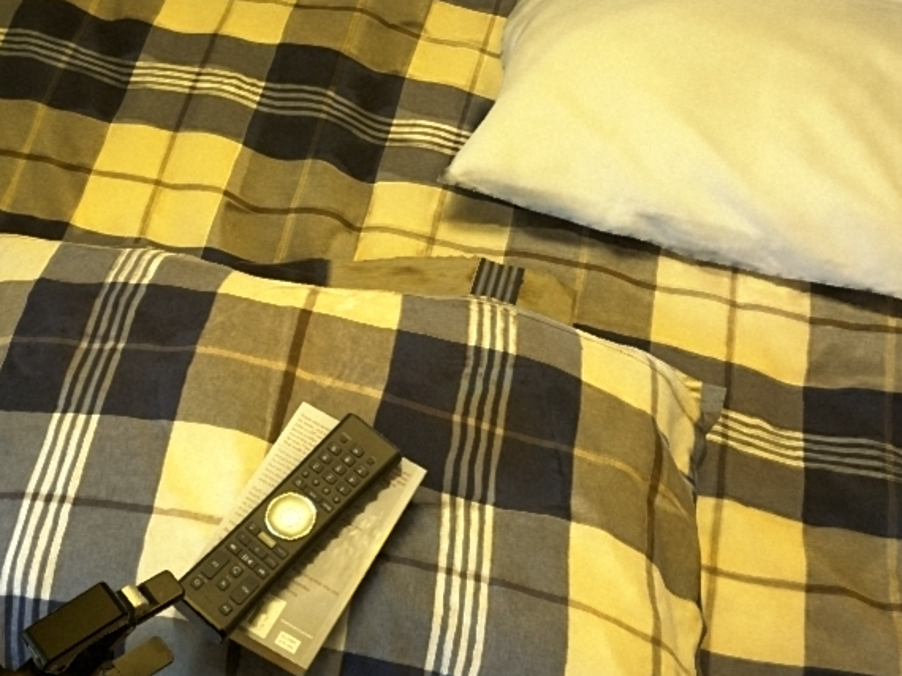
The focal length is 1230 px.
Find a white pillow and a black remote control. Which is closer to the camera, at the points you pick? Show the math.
White pillow: pixel (790, 140), depth: about 123.4 cm
Black remote control: pixel (304, 494), depth: about 85.0 cm
Comparison: 85.0 < 123.4
Answer: black remote control
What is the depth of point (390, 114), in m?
1.367
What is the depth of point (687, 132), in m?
1.236
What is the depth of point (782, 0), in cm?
135.5
